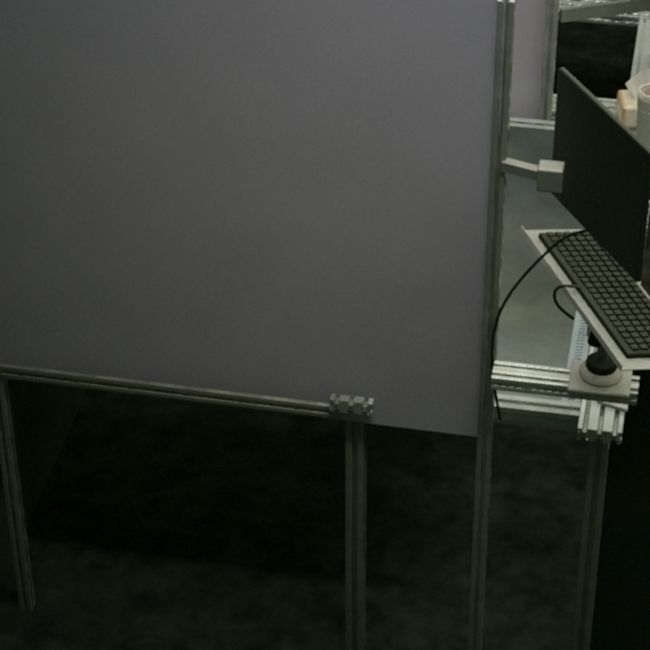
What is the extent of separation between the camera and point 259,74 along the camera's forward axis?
148.05 inches

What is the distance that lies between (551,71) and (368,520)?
3.947ft

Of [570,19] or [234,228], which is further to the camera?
[570,19]

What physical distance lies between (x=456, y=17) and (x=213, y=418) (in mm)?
1977

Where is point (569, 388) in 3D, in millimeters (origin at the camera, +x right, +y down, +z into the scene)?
(474, 124, 3926)

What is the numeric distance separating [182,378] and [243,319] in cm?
22.0

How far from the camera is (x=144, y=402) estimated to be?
17.704 feet

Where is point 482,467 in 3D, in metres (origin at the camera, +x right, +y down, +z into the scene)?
(0.328, 0.296, 4.195)

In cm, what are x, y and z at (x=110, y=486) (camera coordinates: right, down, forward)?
(-54.3, 40.8, 511.1)

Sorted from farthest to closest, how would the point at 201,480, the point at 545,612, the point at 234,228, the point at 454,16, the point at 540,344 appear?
the point at 201,480 > the point at 545,612 > the point at 540,344 > the point at 234,228 > the point at 454,16

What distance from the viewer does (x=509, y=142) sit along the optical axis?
5.01m

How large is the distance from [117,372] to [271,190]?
0.60 metres

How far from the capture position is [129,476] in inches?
202.51

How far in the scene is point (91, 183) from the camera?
3983mm

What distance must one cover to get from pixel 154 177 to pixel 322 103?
392 millimetres

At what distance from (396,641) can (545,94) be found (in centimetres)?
142.9

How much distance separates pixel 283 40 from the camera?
12.162ft

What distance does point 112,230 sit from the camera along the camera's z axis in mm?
4040

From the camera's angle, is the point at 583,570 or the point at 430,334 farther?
the point at 583,570

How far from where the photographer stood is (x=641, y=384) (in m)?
5.43

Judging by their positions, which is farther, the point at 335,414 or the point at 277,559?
the point at 277,559

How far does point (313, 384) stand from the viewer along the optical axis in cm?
416.5

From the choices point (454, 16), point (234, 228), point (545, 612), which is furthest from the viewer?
point (545, 612)
